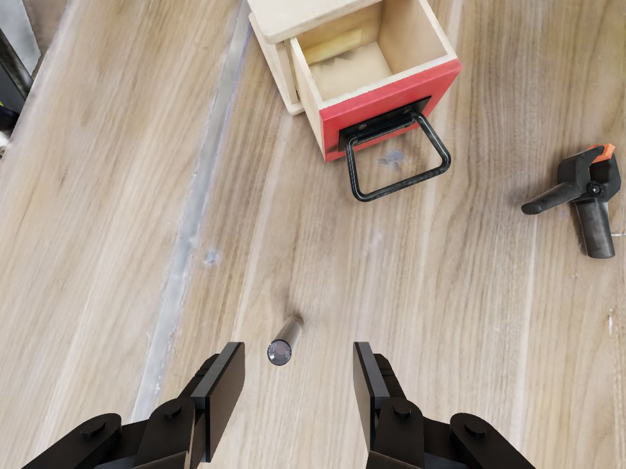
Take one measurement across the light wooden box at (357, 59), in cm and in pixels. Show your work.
Real span ≈ 17.7 cm
Opposite edges: (277, 86), (443, 31)
Span in the image = √((443 - 277)² + (86 - 31)²) = 175 px
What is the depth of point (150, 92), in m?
0.316
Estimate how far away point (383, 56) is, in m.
0.289
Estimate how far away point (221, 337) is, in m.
0.262
